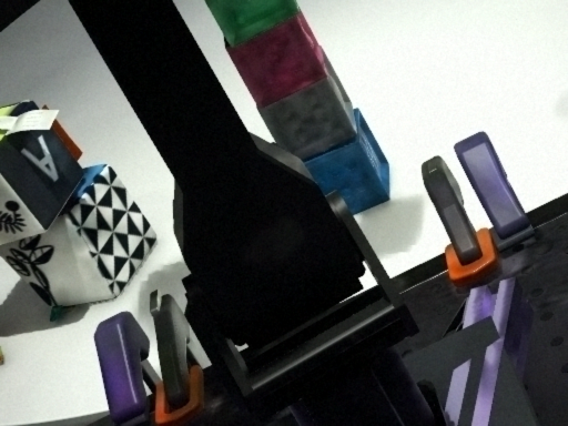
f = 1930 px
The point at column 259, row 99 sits 1.34 m from the camera.
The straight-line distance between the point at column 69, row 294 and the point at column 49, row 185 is 0.10 m.
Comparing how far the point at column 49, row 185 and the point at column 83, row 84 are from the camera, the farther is the point at column 83, row 84.
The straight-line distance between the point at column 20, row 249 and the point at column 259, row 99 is 0.24 m.
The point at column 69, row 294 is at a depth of 1.47 m.
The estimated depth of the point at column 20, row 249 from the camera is 1.46 m.
